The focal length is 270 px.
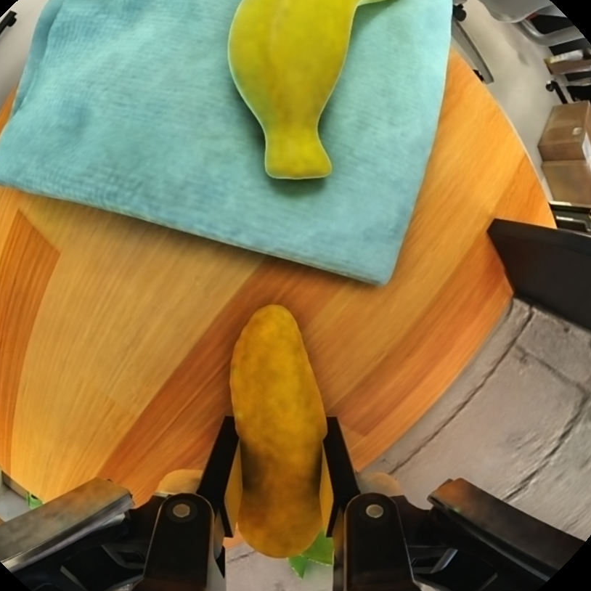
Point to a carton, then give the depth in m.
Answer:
(557, 150), 0.620 m

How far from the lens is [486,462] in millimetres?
78

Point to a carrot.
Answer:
(274, 399)

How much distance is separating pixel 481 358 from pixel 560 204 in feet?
3.665

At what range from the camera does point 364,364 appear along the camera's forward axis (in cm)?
10.1

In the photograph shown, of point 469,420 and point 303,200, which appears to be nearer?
point 303,200

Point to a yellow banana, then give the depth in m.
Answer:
(297,51), 0.037 m

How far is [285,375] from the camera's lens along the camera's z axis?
67mm

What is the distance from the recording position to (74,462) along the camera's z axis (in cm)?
9.4

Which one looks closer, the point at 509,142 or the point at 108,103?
the point at 108,103

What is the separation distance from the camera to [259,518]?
67 mm

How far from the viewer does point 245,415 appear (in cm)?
7.0

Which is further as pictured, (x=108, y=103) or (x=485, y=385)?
(x=485, y=385)

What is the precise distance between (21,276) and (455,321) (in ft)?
0.599

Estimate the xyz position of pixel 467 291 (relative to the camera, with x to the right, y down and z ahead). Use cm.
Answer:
(7.5, -0.1, 10.2)

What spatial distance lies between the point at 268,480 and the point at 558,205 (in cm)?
122.3

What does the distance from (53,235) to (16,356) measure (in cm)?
6.5

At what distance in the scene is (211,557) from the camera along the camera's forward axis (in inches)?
1.30

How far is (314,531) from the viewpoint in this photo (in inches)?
2.90

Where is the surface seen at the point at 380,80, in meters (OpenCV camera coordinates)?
(0.027, -0.066, 0.062)
